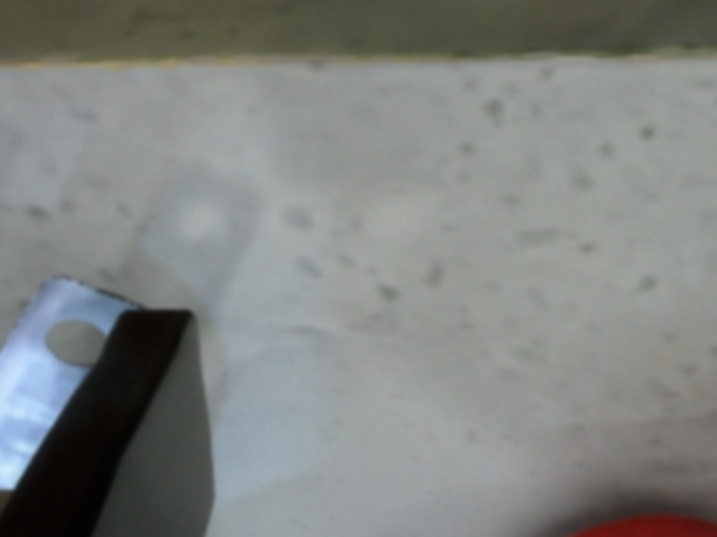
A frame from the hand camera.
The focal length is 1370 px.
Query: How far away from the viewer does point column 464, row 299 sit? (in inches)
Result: Its depth is about 8.9 inches.
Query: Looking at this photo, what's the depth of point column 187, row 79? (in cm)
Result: The camera is 20.3 centimetres from point column 187, row 79.
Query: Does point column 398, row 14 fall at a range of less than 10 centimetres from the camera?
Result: No.
